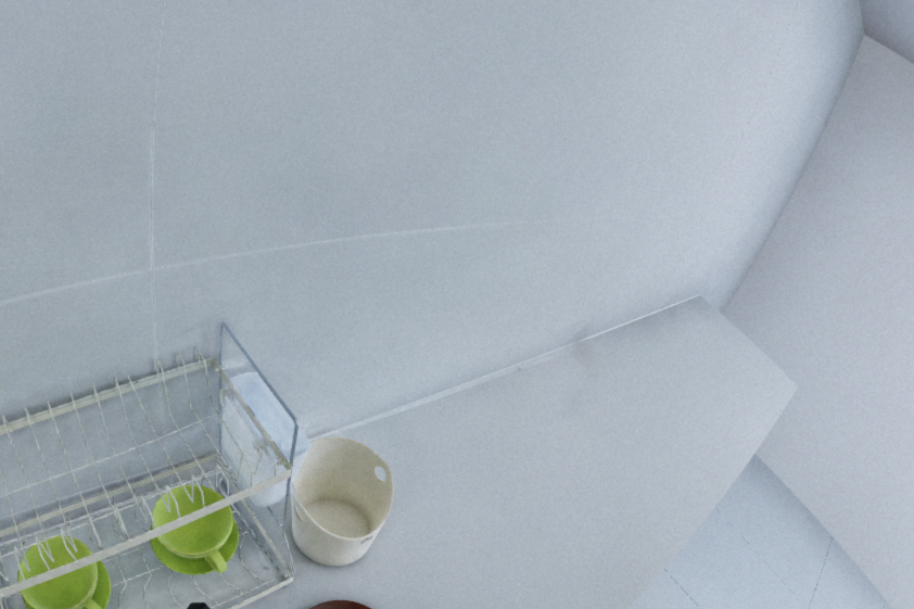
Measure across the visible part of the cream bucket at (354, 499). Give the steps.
Actual span ≈ 18.9 cm
Opposite edges: (311, 558), (365, 446)
Apparent span = sqrt((365 - 311)^2 + (558 - 446)^2) = 124 px
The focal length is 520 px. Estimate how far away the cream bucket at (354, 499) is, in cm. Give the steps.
Distance = focal length * actual span / apparent span = 520 * 18.9 / 124 = 79.3 cm
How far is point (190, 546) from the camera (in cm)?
65.1
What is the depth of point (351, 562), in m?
0.762
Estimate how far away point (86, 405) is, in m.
0.557
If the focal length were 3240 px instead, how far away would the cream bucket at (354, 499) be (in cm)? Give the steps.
Distance = focal length * actual span / apparent span = 3240 * 18.9 / 124 = 493.8 cm
